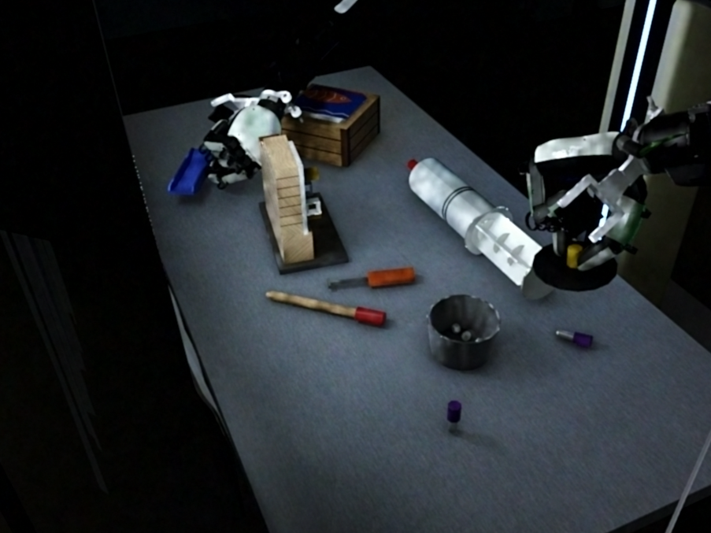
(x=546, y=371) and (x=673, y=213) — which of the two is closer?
(x=546, y=371)

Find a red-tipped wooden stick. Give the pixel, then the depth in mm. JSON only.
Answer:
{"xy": [322, 305], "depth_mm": 1012}

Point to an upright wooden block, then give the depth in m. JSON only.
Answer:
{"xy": [289, 209], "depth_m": 1.034}

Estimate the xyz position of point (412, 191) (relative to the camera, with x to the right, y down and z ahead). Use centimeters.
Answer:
(10.0, -13.2, 126.3)

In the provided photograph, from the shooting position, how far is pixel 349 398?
0.895m

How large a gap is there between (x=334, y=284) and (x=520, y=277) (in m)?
0.268

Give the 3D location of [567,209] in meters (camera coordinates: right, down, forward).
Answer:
(0.203, -0.055, 0.692)

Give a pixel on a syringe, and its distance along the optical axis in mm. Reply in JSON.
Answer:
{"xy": [474, 209], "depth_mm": 1093}

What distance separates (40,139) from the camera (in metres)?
0.551

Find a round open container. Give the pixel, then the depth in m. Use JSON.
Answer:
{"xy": [468, 351], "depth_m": 0.898}

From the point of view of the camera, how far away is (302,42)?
123.1cm

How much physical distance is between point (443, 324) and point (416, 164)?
13.72 inches

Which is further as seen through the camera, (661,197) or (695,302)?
(695,302)

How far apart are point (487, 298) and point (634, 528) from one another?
36.7 centimetres

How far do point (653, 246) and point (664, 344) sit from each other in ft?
1.730

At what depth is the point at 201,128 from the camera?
146.9 cm

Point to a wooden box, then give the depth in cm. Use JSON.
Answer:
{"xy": [339, 108], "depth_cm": 133.4}

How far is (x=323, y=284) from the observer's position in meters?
1.069

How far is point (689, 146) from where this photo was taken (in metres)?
0.658

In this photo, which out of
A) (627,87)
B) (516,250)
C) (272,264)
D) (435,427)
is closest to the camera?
(435,427)

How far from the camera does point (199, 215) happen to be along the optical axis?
48.04 inches

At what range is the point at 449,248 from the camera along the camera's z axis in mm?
1132
